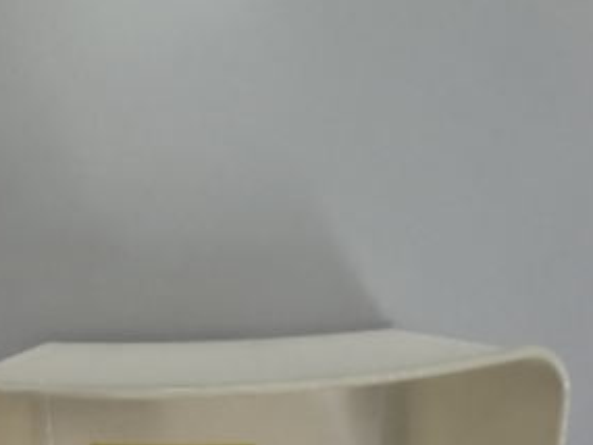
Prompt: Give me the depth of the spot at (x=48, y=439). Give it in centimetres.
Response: 24

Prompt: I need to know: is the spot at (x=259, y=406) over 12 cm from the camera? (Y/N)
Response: Y.

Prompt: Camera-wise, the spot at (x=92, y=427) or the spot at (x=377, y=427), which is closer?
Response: spot at (x=92, y=427)

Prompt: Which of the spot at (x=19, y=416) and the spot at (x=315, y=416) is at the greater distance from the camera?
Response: spot at (x=315, y=416)

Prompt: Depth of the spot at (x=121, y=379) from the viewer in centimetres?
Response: 15

